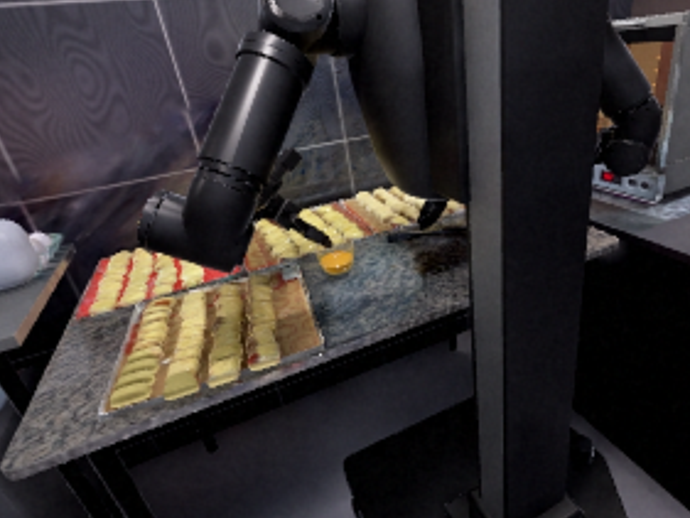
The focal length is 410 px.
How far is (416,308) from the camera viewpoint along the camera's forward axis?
0.808 meters

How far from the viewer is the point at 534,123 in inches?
17.15

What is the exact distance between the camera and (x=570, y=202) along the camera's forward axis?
19.54 inches

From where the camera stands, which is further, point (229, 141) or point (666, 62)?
point (666, 62)

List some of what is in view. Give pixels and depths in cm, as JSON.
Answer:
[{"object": "baking tray", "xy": [283, 295], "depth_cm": 94.3}]

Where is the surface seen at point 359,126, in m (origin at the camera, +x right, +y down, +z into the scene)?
(0.078, -0.464, 1.415)

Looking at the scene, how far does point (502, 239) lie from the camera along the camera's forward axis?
0.494 m

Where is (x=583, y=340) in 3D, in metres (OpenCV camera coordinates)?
(0.798, 0.261, 1.253)

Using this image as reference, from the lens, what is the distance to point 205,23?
1191 millimetres

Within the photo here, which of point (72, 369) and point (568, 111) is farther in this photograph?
point (72, 369)

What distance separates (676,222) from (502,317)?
786 millimetres

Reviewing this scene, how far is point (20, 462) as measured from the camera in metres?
0.670

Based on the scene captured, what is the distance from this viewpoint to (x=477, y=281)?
578 mm

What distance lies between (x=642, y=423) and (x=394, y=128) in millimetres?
1178

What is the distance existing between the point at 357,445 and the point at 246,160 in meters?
1.271

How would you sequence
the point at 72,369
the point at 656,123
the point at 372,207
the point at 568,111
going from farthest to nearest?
the point at 372,207
the point at 72,369
the point at 656,123
the point at 568,111

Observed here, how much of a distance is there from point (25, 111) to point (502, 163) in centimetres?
123.3

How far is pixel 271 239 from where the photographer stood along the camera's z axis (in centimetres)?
119.2
